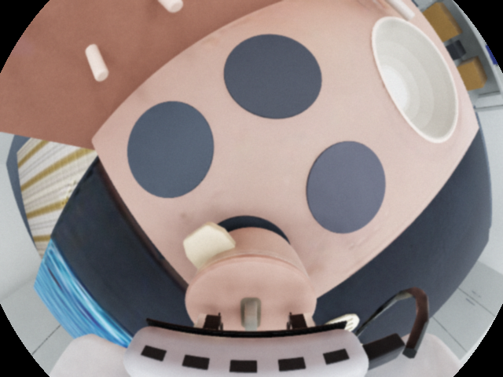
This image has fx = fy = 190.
> how far should the hand go to the side and up or down to be in front of the spot at column 383, row 199
Report lengths in cm. Answer in JSON. Use signs: + is right and down.
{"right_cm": 15.4, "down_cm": -6.4}
> How far is the fingertip position from the spot at column 220, row 135, in cm? Answer in JSON.
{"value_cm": 16.0}
> distance camera the spot at column 446, row 177
Report lengths in cm. Answer in JSON.
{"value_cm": 18.2}
> fingertips to the spot at column 383, row 199, forward component along the gripper's axis only, in cm? Answer in JSON.
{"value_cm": 9.1}
> My hand camera: how far up or down to the spot at column 446, row 177 from my aim, in cm? Answer in JSON. Positive means down.
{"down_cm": -9.3}
> What direction, left or right, puts the gripper in line with the spot at column 446, row 177? Answer in JSON.
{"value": "right"}
